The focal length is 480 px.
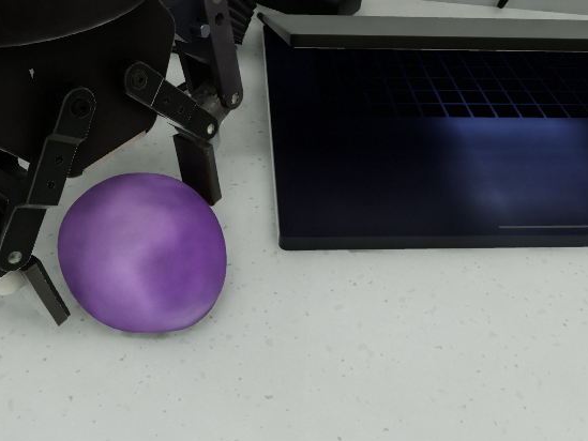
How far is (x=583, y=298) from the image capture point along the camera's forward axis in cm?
28.2

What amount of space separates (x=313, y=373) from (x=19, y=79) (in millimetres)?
178

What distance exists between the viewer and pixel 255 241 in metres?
0.289

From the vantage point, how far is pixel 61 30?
123 mm

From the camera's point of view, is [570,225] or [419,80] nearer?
[570,225]

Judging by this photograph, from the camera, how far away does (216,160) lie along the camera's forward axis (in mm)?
334

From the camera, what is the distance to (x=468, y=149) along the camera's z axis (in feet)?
1.122

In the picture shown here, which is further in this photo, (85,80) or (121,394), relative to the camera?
(121,394)

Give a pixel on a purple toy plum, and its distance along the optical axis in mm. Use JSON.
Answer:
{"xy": [159, 274], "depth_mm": 202}

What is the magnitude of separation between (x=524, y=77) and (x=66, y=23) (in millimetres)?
388

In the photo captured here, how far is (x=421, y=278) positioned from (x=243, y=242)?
0.105 metres

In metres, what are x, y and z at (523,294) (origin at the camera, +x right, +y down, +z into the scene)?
(0.128, 0.042, 0.280)

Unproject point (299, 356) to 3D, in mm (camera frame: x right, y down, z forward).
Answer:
(2, 68, 243)

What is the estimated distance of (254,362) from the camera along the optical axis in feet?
0.784

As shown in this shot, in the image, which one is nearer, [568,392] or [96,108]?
[96,108]

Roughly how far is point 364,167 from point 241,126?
3.98 inches

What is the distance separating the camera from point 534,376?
0.248m

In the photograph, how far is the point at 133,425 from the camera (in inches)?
8.44
